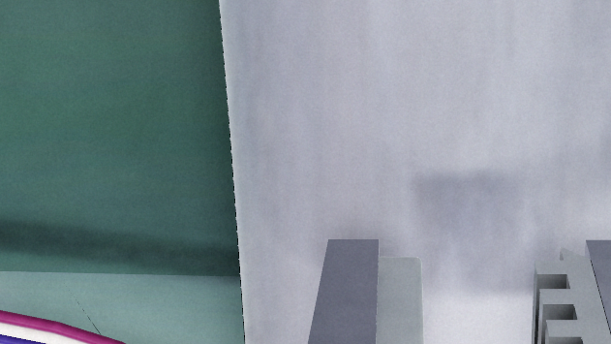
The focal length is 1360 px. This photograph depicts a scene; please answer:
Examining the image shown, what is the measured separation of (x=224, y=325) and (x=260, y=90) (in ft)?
0.233

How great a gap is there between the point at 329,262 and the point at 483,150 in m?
0.015

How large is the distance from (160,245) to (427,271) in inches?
2.60

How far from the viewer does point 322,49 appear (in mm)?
99

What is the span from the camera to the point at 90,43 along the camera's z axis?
154mm

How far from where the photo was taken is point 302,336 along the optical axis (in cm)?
11.9

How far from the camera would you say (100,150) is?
16.1cm

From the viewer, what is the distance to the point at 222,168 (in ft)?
0.528

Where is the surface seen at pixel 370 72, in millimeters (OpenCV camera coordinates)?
(5, -7, 98)

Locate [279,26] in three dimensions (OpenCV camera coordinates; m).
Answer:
(-0.002, -0.011, 0.101)

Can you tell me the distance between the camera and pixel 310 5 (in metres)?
0.097

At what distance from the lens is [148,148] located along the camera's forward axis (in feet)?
0.526

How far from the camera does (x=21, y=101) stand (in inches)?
6.23

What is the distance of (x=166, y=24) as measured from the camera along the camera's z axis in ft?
0.498

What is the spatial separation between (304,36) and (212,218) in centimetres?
6.8

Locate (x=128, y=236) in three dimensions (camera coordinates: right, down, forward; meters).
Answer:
(-0.021, 0.008, 0.167)
